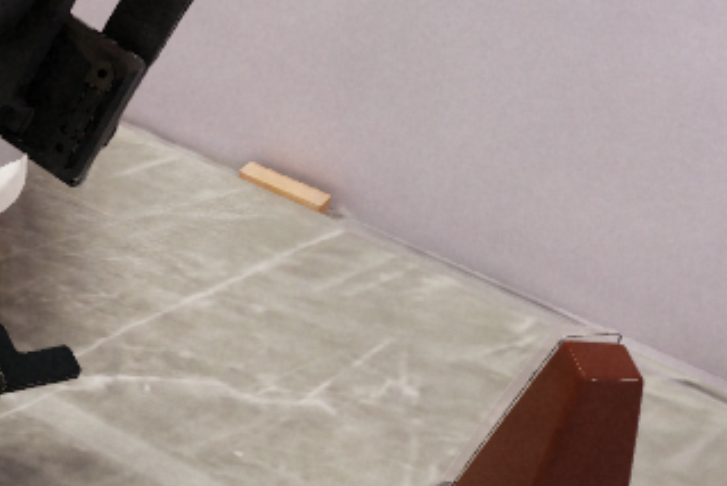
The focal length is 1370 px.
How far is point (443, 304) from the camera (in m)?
1.00
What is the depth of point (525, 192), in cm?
102.2
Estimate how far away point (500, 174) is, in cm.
102.5
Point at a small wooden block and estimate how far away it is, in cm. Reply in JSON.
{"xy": [272, 179], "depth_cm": 109.0}
